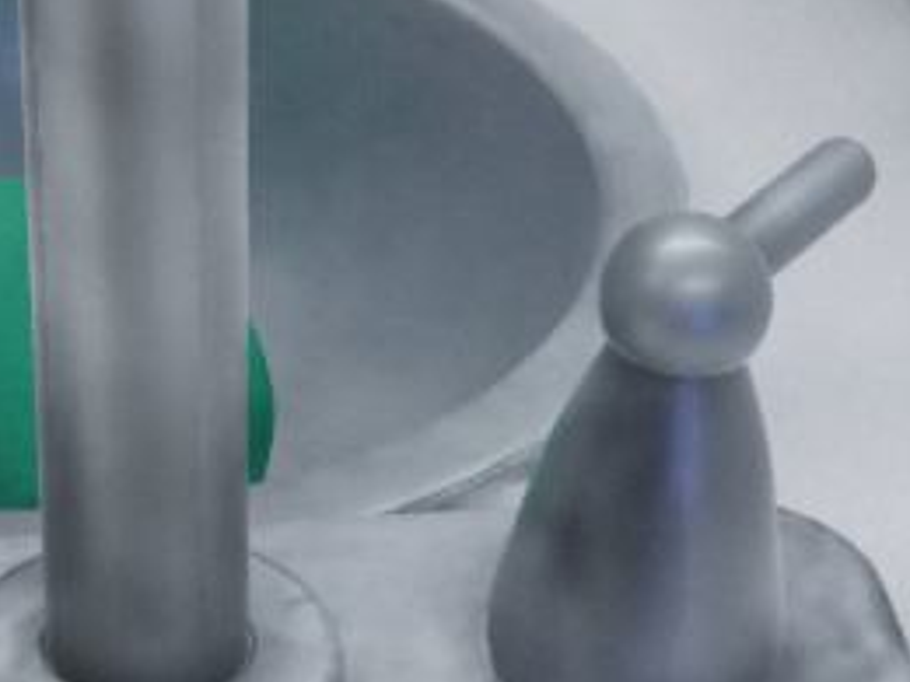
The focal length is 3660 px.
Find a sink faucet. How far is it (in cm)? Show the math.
Pixel: (127, 26)
Opposite edges: (32, 279), (248, 279)
Size in pixels = 248 - 32 = 216 px
Real size ≈ 1.9 cm
Depth = focal length × real size / size in pixels = 3660 × 1.9 / 216 = 32.2 cm
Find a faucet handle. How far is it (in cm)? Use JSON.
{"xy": [684, 620], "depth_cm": 35.8}
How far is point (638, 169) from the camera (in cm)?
47.6
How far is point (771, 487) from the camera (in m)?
0.361
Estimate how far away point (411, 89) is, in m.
0.517
